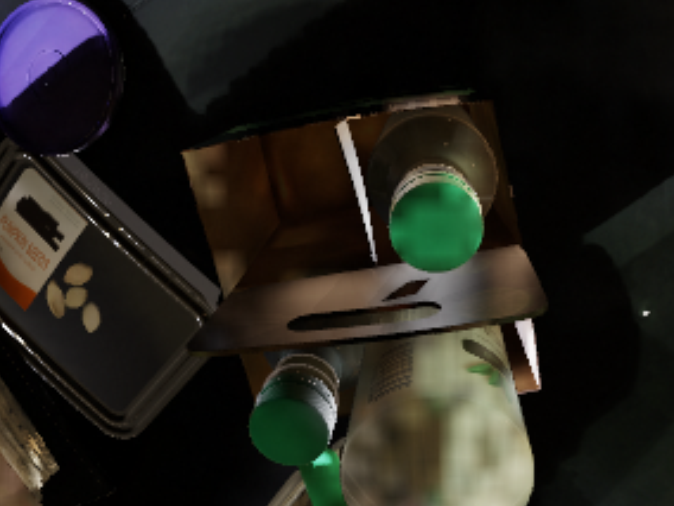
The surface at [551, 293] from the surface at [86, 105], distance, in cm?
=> 27.2 centimeters
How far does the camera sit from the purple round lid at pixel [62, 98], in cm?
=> 34.1 centimeters
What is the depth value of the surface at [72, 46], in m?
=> 0.333 meters
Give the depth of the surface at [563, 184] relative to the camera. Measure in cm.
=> 32.9 centimeters
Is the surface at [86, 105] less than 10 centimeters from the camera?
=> no
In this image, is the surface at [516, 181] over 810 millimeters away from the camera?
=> no
